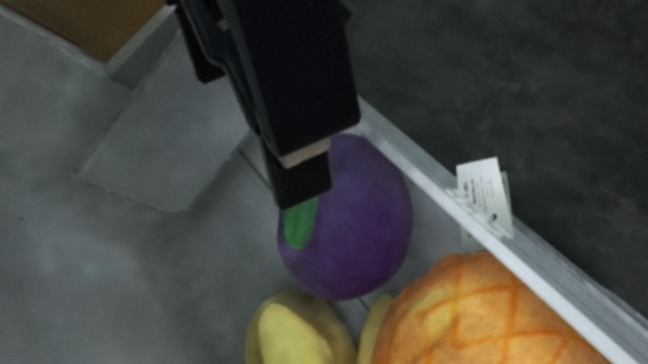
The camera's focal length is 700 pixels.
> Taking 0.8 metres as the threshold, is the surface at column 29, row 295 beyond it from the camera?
No.
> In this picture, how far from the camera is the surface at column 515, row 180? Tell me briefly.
Depth: 1.35 metres.
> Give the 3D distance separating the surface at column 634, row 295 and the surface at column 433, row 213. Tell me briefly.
It's about 0.91 metres.
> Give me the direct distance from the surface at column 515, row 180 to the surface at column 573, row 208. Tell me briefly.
approx 0.13 metres
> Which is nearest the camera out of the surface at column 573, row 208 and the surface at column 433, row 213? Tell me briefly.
It looks like the surface at column 433, row 213 is nearer.
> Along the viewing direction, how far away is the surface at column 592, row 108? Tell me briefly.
The depth is 1.30 metres.
